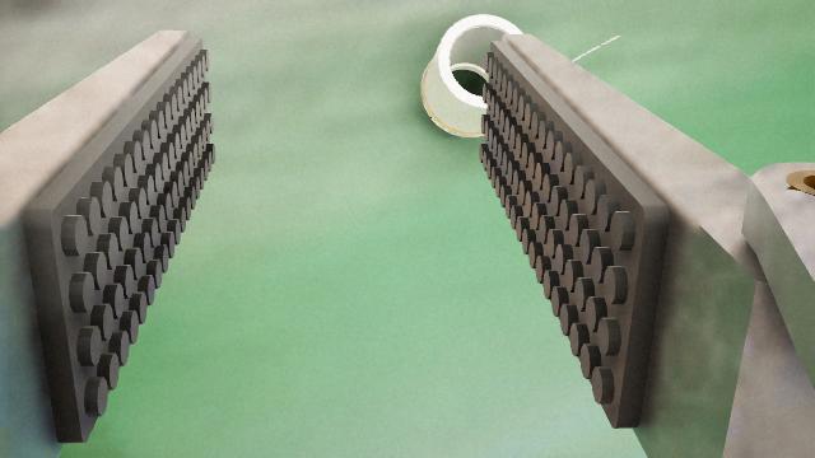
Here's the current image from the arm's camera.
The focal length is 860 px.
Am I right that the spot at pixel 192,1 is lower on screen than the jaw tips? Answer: no
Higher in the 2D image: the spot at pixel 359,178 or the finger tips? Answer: the finger tips
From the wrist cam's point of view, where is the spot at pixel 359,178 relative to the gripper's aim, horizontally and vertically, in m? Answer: right by 0.003, down by 0.045
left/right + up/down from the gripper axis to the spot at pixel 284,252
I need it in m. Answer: left by 0.018, down by 0.062
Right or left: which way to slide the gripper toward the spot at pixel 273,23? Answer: left
